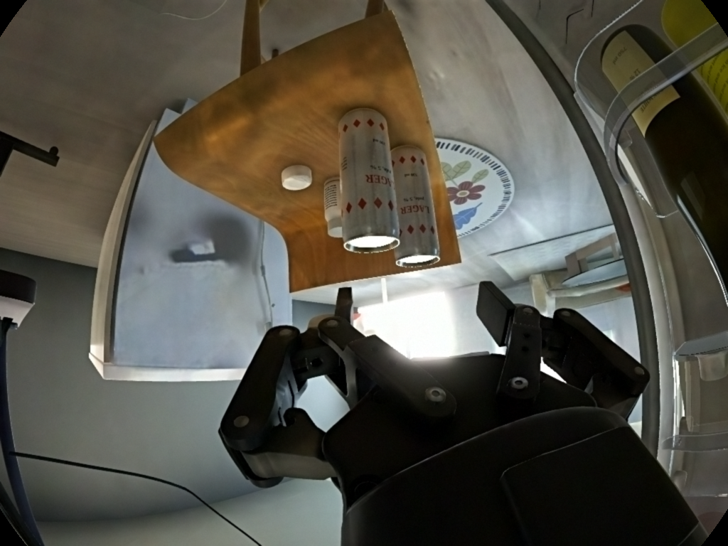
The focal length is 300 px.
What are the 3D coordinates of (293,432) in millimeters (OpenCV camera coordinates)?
(-19, 44, 73)

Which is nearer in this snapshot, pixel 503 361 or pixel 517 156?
pixel 503 361

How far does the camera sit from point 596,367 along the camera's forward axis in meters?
0.09

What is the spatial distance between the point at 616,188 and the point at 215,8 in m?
0.95

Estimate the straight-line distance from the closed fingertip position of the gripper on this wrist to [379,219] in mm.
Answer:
110

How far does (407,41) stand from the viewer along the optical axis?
0.71 metres

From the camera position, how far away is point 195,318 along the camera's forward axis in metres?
0.74

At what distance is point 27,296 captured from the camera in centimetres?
11.9

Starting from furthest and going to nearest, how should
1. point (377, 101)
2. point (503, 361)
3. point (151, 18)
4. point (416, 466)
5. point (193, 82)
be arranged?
point (193, 82)
point (151, 18)
point (377, 101)
point (503, 361)
point (416, 466)

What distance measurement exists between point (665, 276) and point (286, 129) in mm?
441

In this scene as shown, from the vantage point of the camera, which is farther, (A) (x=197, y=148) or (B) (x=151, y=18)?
(B) (x=151, y=18)

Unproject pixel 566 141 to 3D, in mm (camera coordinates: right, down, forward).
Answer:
(1000, -649, 1144)

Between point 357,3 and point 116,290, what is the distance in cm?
102.3

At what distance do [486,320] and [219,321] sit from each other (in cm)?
82.6

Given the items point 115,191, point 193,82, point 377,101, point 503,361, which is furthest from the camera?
point 115,191

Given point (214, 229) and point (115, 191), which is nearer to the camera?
point (214, 229)

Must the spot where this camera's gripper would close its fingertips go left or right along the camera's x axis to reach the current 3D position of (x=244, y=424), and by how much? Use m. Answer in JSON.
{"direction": "left", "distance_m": 0.061}

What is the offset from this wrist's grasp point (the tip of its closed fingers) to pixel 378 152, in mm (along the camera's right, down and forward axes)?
(-15, -133, 108)

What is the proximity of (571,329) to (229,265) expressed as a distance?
0.92 meters

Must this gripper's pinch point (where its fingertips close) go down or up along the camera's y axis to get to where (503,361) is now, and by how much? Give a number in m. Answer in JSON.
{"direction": "down", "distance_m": 0.018}

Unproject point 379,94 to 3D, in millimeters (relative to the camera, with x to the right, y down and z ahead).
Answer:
(17, -188, 277)

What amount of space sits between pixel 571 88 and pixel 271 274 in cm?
97.5

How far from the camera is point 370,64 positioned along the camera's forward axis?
241 millimetres

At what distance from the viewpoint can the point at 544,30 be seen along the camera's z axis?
28.7 centimetres

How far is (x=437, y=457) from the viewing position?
0.04 meters

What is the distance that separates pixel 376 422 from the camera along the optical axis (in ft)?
0.24

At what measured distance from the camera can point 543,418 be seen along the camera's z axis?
0.04 meters
